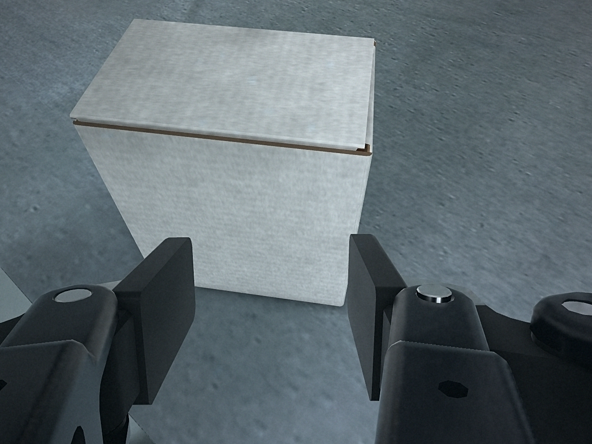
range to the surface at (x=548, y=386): 5.8 cm
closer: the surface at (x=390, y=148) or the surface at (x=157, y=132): the surface at (x=157, y=132)
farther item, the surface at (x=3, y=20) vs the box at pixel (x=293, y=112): the surface at (x=3, y=20)
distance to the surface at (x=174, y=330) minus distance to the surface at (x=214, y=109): -10.7 cm
